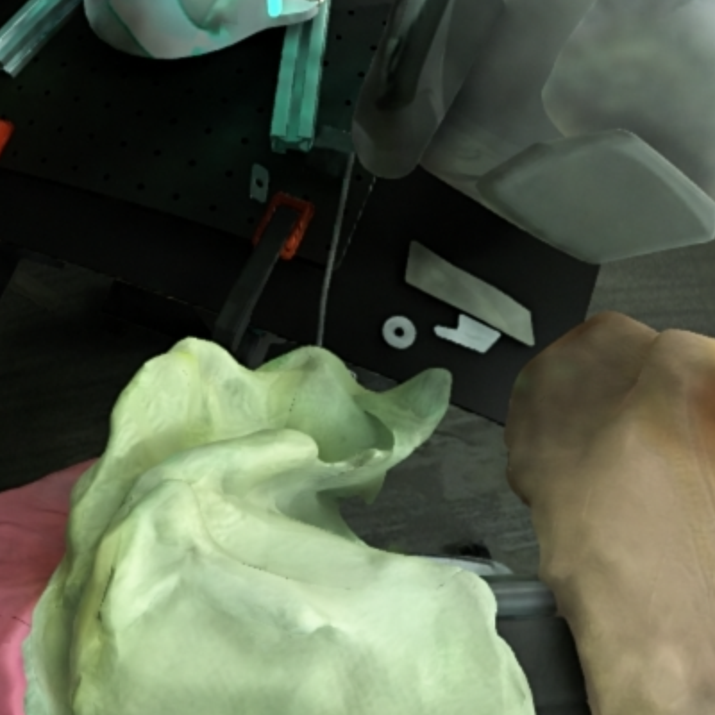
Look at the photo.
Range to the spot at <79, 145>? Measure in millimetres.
Depth: 392 mm.
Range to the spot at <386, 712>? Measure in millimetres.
Depth: 117 mm.
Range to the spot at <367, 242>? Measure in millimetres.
Depth: 405 mm.
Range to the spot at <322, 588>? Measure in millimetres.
Depth: 128 mm.
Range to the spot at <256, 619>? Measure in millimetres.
Depth: 114 mm.
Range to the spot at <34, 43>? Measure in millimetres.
Depth: 396 mm.
